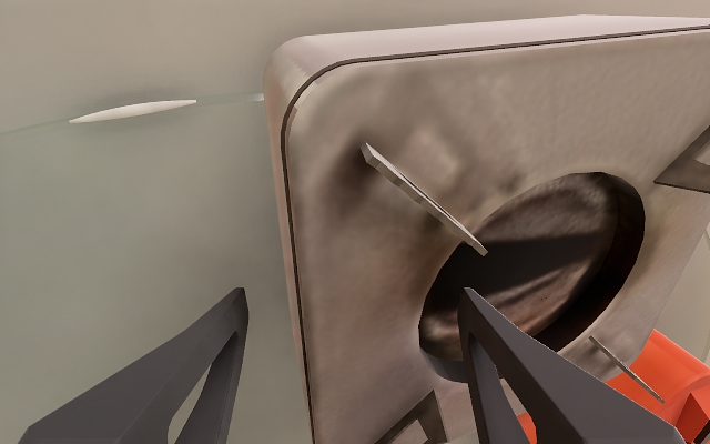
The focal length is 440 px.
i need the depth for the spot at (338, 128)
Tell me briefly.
The camera depth at the spot at (338, 128) is 9.7 centimetres.
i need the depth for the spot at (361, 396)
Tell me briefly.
The camera depth at the spot at (361, 396) is 15.3 centimetres.
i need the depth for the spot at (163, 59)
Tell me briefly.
The camera depth at the spot at (163, 59) is 16.1 centimetres.
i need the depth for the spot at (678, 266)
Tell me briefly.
The camera depth at the spot at (678, 266) is 18.5 centimetres.
